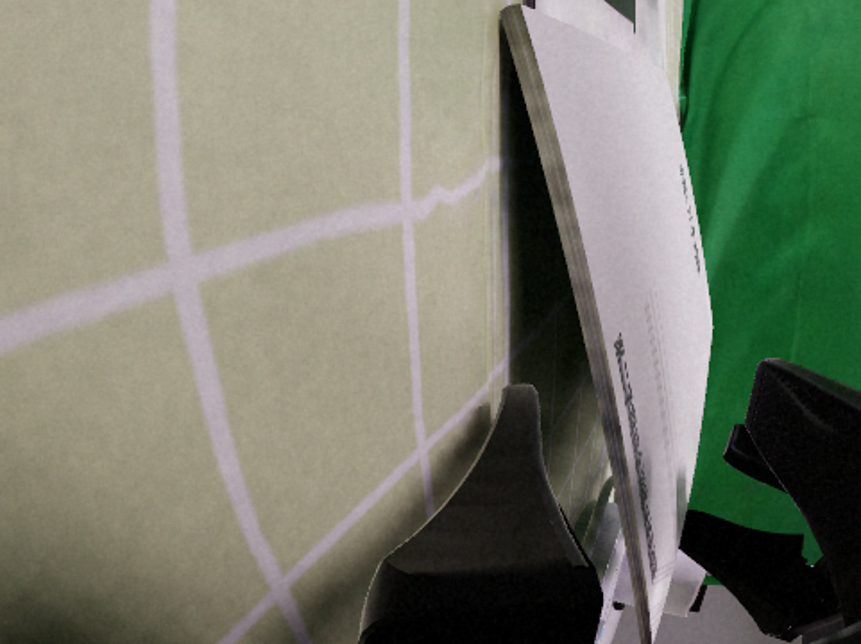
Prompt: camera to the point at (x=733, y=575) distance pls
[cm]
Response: 17.8

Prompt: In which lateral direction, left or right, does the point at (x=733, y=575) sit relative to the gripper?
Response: right

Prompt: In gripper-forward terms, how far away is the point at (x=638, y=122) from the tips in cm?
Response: 9.5

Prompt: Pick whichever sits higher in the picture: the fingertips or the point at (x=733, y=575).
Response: the fingertips

